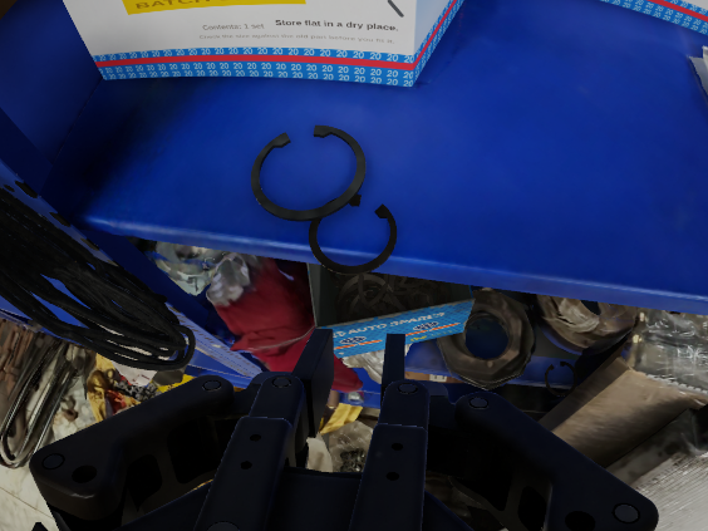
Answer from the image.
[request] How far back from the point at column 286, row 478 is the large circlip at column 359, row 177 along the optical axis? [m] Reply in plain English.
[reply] How much farther the large circlip at column 359, row 177 is than the point at column 286, row 478 from the camera: 0.158 m.
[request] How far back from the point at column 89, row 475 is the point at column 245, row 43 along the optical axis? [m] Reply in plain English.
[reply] How much farther the point at column 245, row 43 is than the point at column 89, row 475 from the camera: 0.182 m.
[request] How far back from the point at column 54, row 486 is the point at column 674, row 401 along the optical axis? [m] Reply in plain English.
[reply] How much farther the point at column 674, row 401 is than the point at column 54, row 486 from the camera: 0.340 m.
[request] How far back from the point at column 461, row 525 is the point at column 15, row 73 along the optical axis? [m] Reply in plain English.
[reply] How much farther the point at column 15, row 73 is than the point at column 461, row 525 from the camera: 0.264 m.
